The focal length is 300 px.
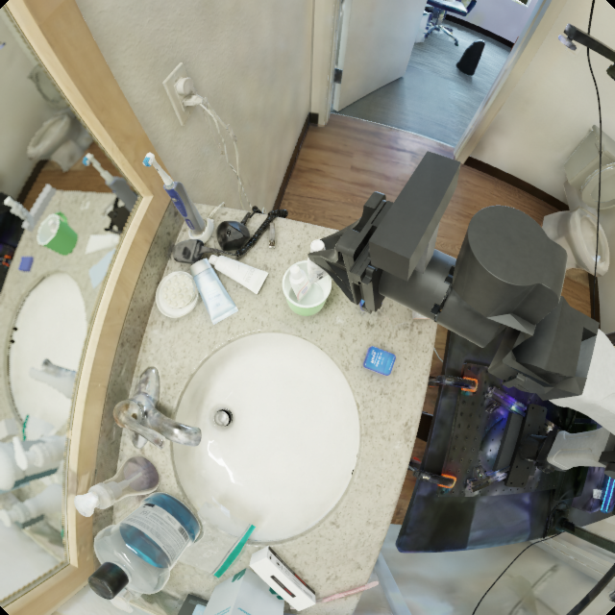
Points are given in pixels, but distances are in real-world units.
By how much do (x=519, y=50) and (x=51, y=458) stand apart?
82.49 inches

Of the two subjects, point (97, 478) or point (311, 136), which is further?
point (311, 136)

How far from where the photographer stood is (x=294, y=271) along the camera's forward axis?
0.44 m

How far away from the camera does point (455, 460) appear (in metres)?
0.52

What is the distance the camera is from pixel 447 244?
1509 mm

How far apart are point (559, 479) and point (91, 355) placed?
1090mm

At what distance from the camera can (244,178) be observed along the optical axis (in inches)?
35.82

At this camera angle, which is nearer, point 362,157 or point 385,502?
point 385,502

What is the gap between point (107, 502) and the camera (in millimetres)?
305

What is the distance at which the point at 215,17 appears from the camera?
37.9 cm

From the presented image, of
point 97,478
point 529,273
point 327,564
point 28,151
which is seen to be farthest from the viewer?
point 327,564

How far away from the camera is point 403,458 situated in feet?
1.55

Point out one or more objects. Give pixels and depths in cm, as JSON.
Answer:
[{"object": "soap pump bottle", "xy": [124, 481], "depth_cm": 37.0}, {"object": "electric toothbrush", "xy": [193, 213], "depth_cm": 48.1}, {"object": "faucet", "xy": [130, 420], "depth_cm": 37.1}, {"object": "blue mouthwash bottle", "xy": [125, 544], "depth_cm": 25.4}, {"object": "small white box", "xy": [275, 565], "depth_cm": 38.5}]

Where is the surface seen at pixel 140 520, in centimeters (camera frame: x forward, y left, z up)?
(32.6, 26.1, -33.3)

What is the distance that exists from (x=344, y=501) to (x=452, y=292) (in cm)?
44.2

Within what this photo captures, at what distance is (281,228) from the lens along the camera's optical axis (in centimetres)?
57.1

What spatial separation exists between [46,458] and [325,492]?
51.7 centimetres

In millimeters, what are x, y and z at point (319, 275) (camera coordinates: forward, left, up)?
(391, -16, 43)
